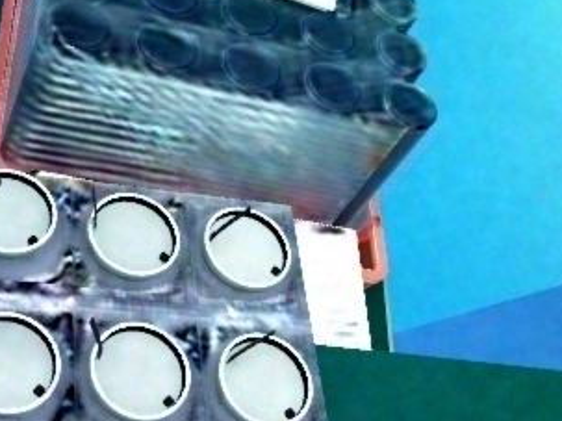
Can you tell me whether pixel 408,43 or pixel 101,193 is closer to the camera?
Pixel 101,193 is in front.
By what amount is pixel 549,162 deeper than pixel 52,151?
Around 46.7 in deeper.
Compared with pixel 518,203, is pixel 141,78 farther from the camera?
No.
What's the distance between pixel 101,193 and pixel 141,78?
Straight line: 11.9 in.
